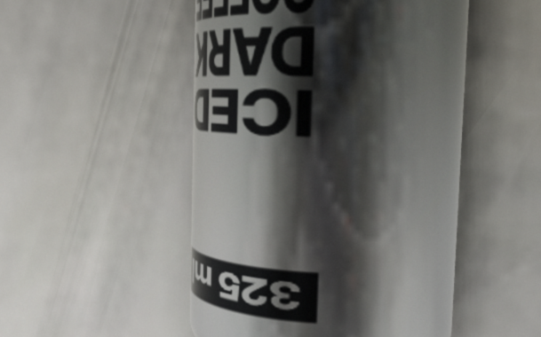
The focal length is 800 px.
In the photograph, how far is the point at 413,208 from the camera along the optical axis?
150mm

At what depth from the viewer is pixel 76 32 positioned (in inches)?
7.21

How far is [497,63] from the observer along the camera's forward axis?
0.617 ft

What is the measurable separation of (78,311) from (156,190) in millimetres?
42

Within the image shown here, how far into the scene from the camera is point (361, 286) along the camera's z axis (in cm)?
14.8

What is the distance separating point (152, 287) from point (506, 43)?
113 mm

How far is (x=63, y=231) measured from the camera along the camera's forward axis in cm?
21.0

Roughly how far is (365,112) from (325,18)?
0.018 meters

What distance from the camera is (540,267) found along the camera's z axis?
18.7cm

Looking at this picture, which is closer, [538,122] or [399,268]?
[399,268]

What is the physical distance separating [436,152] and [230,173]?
39 mm

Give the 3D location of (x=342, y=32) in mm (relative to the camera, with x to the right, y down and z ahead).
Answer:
(13, -24, 143)

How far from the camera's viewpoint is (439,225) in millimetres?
156

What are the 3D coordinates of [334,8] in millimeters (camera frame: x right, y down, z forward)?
(11, -28, 143)

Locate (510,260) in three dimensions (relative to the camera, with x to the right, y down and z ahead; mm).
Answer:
(56, 22, 190)

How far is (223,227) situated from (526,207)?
0.248 ft

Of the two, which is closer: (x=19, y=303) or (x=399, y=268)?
(x=399, y=268)

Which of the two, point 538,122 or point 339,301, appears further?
point 538,122

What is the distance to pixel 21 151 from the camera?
0.179 m

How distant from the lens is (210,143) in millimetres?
157

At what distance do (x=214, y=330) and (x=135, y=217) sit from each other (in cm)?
7.1
